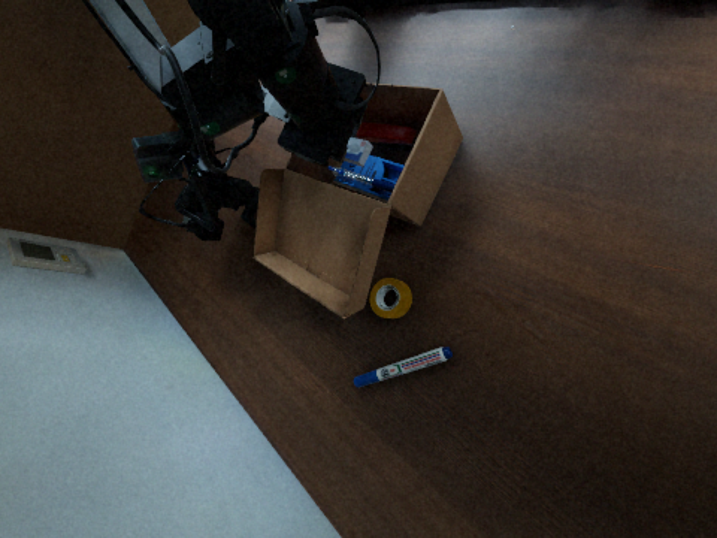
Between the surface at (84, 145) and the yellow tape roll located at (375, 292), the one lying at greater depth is the surface at (84, 145).
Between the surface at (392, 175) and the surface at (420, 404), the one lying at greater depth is the surface at (392, 175).
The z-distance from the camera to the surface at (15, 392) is 35.9 cm.
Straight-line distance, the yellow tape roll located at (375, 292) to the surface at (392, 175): 17.4 cm.
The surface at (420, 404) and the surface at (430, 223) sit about 23.6 cm from each other.
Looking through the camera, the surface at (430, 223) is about 42.7 cm away.
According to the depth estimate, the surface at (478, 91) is 42.5 cm from the camera.
